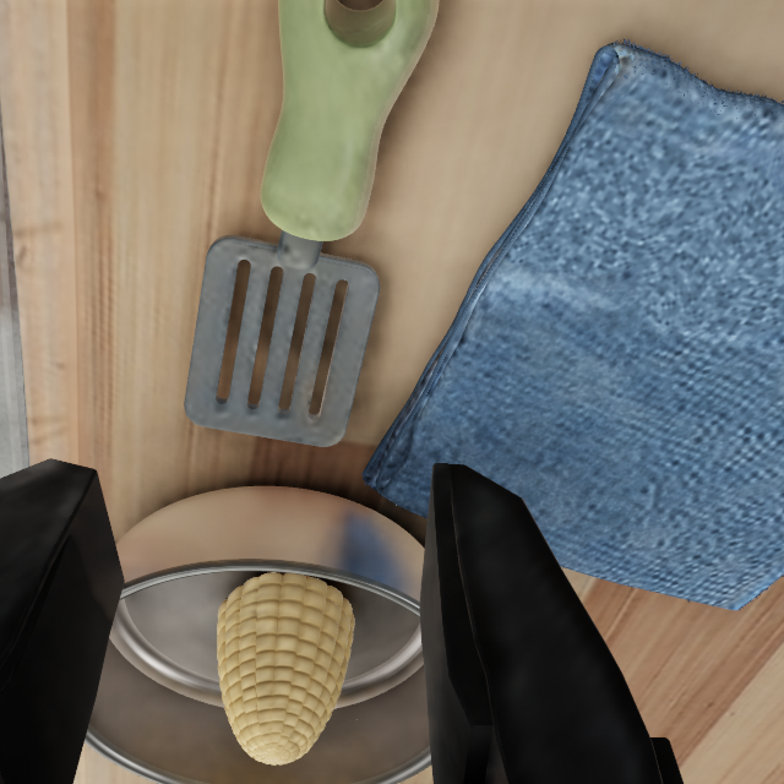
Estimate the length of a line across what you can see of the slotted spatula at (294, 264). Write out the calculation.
Physical span ≈ 7.8 cm
Edges: (259, 435), (348, 8)
Span in pixels = √((348 − 259)² + (435 − 8)²) = 436 px
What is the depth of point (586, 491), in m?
0.18
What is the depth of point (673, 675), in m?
0.24
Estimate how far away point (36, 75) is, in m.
0.14
